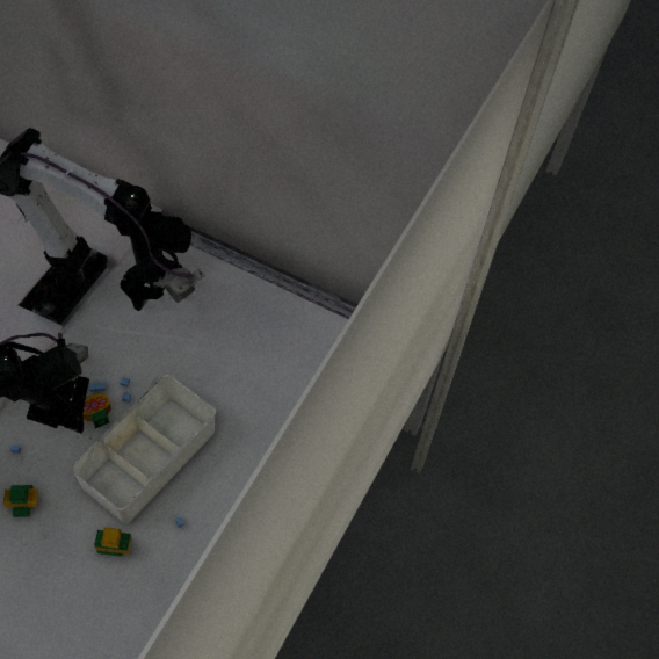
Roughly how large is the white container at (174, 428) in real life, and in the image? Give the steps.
Real span ≈ 29.1 cm
Opposite edges: (95, 498), (198, 395)
Span in the image = √((198 - 95)² + (498 - 395)²) = 146 px
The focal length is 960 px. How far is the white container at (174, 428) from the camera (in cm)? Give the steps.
Distance = focal length × real span / span in the image = 960 × 29.1 / 146 = 191.3 cm
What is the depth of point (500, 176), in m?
1.756
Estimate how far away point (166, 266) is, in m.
1.972
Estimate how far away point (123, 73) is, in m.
2.019
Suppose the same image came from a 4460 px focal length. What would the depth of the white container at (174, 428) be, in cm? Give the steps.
Distance = focal length × real span / span in the image = 4460 × 29.1 / 146 = 888.9 cm
